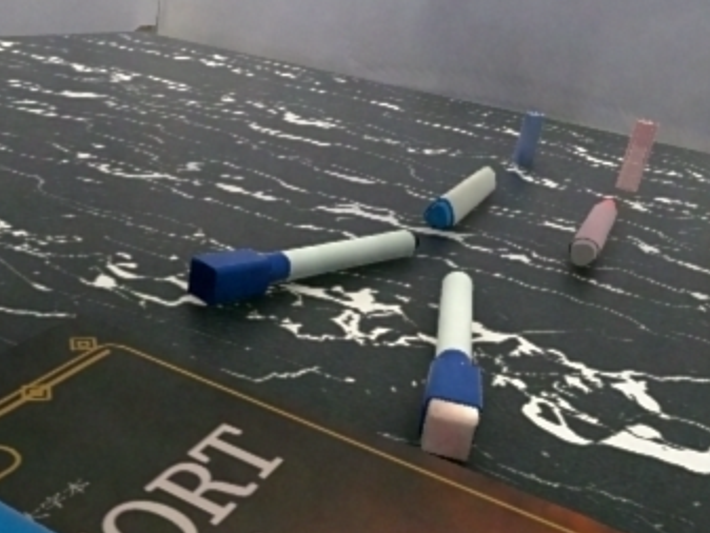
Between the blue marker cap at (456,409) and the white marker at (348,255), the distance is 11.1 cm.
The estimated depth of the white marker at (348,255) from the camera is 29.4 cm.
From where the picture was taken, point (171,521) is about 11.9 cm away.
For the dark blue cap at (241,283) versus the blue marker cap at (456,409), the deeper object is the dark blue cap.
The depth of point (287,245) is 31.5 cm.
